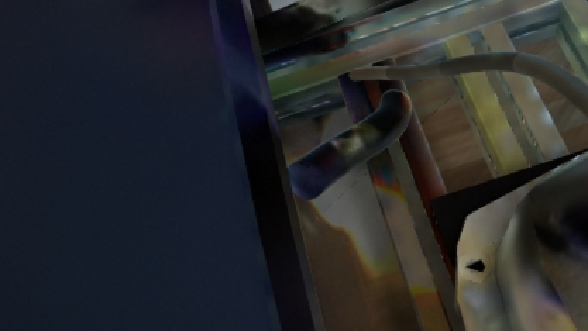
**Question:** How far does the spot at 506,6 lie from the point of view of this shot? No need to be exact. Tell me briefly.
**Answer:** Looks like 40 cm.

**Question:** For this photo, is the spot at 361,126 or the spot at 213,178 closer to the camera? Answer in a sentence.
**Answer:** The spot at 213,178 is closer.

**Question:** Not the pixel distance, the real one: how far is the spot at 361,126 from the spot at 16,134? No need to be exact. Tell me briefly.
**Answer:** About 16 cm apart.

